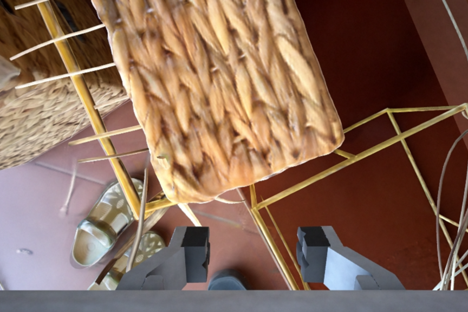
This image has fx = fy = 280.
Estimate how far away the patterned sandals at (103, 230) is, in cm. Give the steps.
Physical span ≈ 8.5 cm
Edge pixels: (86, 217), (116, 240)
Span in the image = sqrt((116 - 86)^2 + (240 - 217)^2) = 38 px
Distance = focal length * physical span / span in the image = 280 * 8.5 / 38 = 62.6 cm
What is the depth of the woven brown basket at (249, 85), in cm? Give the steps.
Physical span ≈ 17.7 cm
Edge pixels: (93, 130), (310, 42)
Span in the image = sqrt((310 - 93)^2 + (130 - 42)^2) = 234 px
Distance = focal length * physical span / span in the image = 280 * 17.7 / 234 = 21.2 cm
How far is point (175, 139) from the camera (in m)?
0.215
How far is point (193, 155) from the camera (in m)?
0.218
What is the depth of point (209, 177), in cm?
22.0
